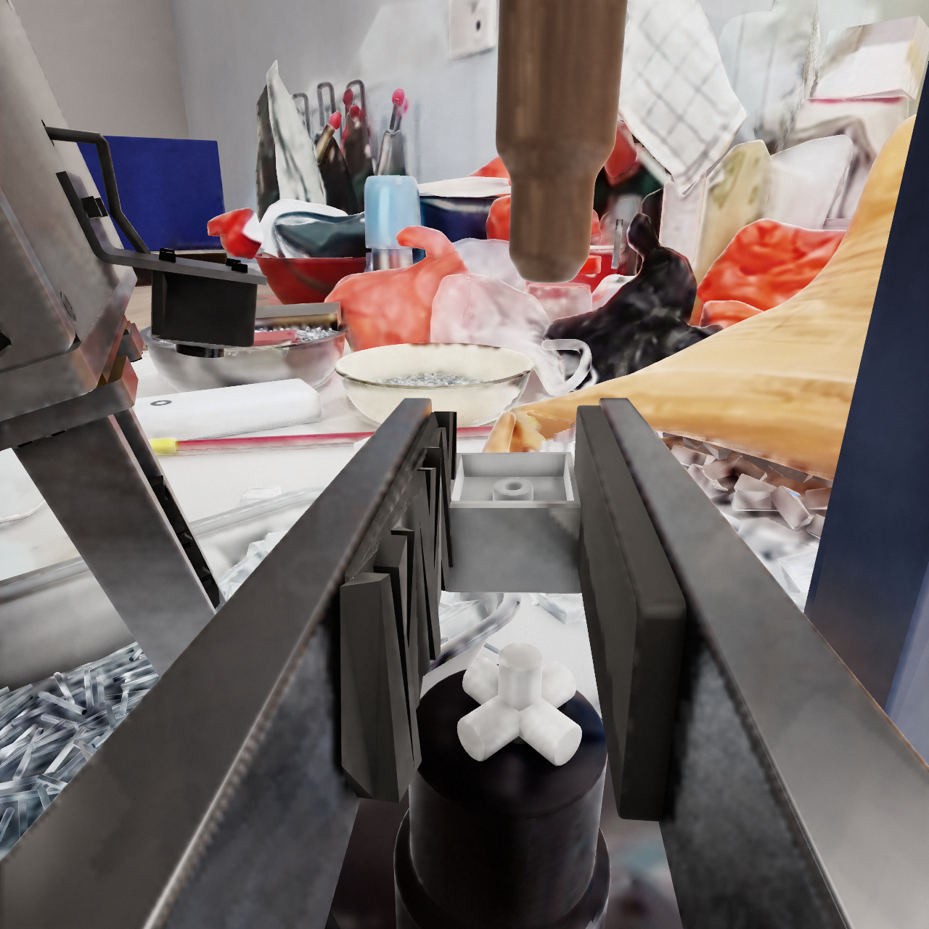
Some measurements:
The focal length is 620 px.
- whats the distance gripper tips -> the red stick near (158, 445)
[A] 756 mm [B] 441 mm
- B
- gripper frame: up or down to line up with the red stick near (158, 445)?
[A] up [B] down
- B
